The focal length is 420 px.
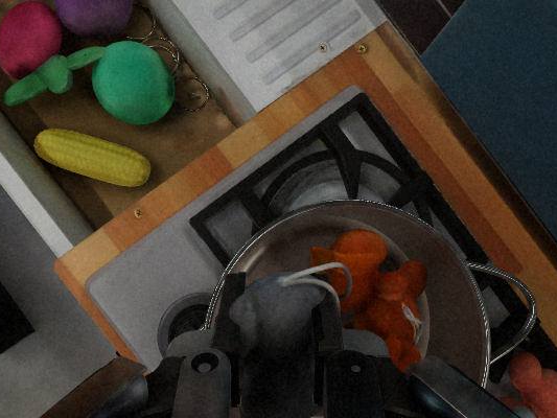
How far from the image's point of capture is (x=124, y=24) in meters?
0.355

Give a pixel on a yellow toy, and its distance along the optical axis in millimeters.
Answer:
[64, 143], 323 millimeters

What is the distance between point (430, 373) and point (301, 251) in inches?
6.04

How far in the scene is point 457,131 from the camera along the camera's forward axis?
303 mm

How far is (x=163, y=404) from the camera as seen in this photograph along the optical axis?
0.094 metres

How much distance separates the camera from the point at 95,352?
0.798 metres

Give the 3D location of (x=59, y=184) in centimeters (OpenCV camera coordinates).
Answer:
(-17.8, -2.0, 34.3)

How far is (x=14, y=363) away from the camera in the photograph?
2.555 feet

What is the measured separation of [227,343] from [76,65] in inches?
11.14

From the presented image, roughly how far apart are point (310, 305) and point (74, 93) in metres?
0.323

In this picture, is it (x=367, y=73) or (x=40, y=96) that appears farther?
(x=40, y=96)

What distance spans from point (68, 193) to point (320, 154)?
214mm

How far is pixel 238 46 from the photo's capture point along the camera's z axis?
287 millimetres

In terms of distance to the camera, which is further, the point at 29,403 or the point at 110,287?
the point at 29,403

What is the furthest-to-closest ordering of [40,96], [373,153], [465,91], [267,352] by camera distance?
[40,96] → [373,153] → [465,91] → [267,352]

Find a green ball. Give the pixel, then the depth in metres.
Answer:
(116, 79), 0.312 metres

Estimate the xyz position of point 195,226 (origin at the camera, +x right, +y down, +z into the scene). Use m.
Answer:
(-0.049, 0.010, 0.251)

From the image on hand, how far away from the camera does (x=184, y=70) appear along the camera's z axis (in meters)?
0.384

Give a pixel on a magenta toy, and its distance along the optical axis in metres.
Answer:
[27,40], 0.318 metres

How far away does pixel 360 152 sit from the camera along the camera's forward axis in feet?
0.872
